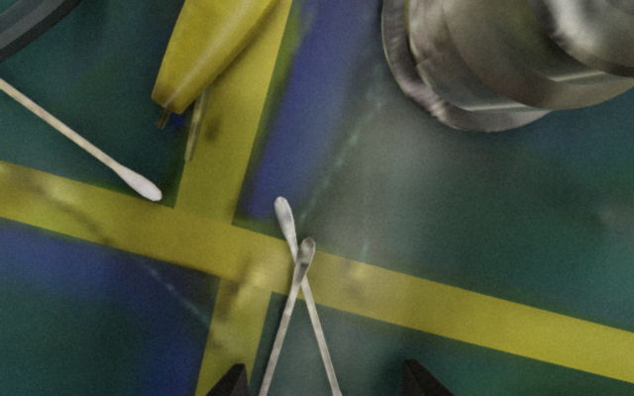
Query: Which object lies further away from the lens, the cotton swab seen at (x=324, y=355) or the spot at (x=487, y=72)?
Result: the cotton swab seen at (x=324, y=355)
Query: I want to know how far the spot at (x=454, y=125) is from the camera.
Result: 3.5 in
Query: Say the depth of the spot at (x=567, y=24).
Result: 1.8 in
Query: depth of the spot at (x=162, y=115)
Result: 3.5 in
